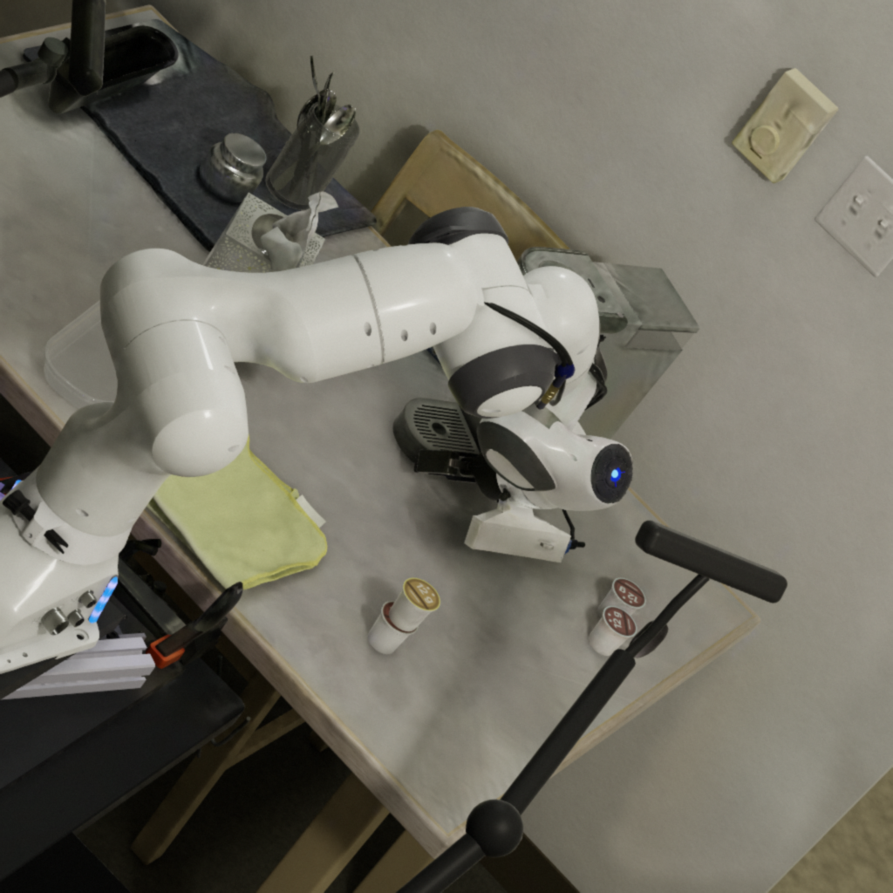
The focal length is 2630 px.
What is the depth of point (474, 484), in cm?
330.4
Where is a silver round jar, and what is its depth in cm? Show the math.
Location: (215, 168)
Endpoints: (204, 158), (254, 191)
Size in the image = √((254 − 204)² + (191 − 158)²) = 60 px
Actual size ≈ 7.8 cm
Distance from the camera = focal length × actual size / size in the image = 2630 × 7.8 / 60 = 341.9 cm
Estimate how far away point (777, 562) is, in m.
3.55
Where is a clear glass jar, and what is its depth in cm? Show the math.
Location: (314, 156)
Endpoints: (286, 141), (336, 172)
Size in the image = √((336 − 286)² + (172 − 141)²) = 59 px
Actual size ≈ 7.7 cm
Distance from the camera = focal length × actual size / size in the image = 2630 × 7.7 / 59 = 343.2 cm
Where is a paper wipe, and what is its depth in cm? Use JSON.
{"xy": [302, 234], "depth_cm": 322.3}
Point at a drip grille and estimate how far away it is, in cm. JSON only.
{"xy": [415, 403], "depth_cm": 330.4}
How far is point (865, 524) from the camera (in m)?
3.46
